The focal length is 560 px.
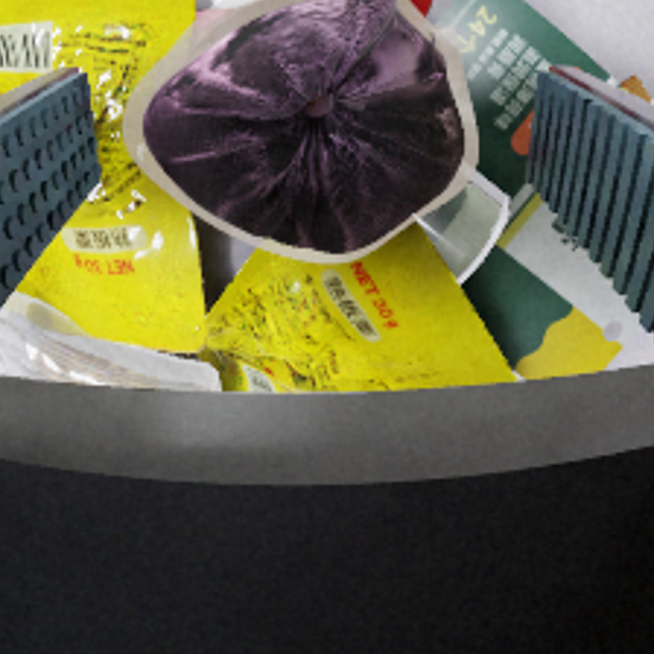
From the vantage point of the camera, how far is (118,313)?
158 millimetres

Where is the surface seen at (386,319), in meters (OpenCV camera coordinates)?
(0.016, -0.002, 0.150)

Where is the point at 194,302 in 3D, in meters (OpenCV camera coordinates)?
(-0.037, -0.006, 0.155)

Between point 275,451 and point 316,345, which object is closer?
point 275,451

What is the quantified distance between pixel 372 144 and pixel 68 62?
93 millimetres

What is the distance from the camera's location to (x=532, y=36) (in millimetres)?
131

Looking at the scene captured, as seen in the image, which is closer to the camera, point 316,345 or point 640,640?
point 640,640

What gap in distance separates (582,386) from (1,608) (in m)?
0.025

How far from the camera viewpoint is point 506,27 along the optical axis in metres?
0.131

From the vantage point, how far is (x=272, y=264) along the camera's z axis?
15.7cm

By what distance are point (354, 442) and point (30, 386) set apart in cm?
1.5

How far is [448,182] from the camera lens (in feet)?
0.327

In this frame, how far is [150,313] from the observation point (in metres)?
0.157

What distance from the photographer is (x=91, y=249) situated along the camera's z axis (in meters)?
0.151

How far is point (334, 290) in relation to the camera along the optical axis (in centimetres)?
15.1

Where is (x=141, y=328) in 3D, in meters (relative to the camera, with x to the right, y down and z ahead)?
(-0.054, 0.002, 0.159)

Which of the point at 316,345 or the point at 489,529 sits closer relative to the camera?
the point at 489,529

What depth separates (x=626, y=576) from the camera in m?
0.016
